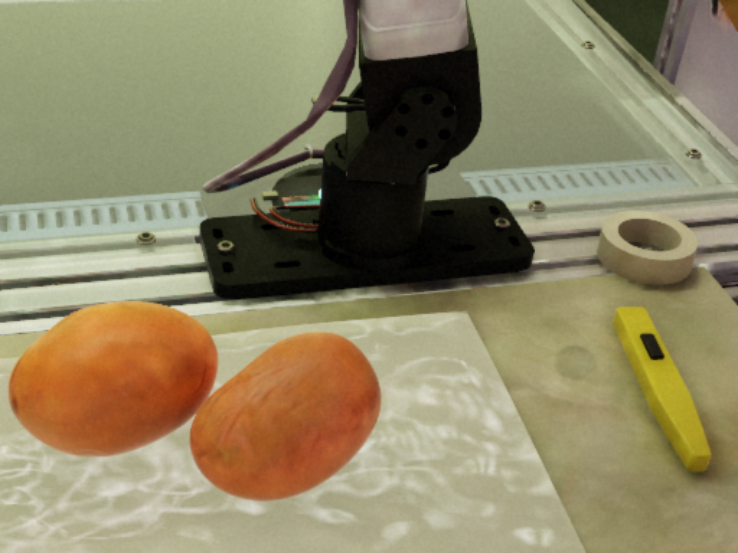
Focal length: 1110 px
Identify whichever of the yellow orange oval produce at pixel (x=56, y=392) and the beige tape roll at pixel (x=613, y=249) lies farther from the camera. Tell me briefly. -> The beige tape roll is farther.
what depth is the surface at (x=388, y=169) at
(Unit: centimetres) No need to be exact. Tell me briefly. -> The surface at (x=388, y=169) sits about 61 cm away.
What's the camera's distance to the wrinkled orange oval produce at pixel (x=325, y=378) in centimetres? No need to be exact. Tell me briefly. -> The wrinkled orange oval produce at pixel (x=325, y=378) sits about 50 cm away.
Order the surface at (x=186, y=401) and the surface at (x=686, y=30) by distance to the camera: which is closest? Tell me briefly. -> The nearer one is the surface at (x=186, y=401).
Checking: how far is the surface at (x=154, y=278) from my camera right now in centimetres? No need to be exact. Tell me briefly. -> 65 cm from the camera.
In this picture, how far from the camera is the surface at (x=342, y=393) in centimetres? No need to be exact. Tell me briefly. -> Maybe 50 cm.
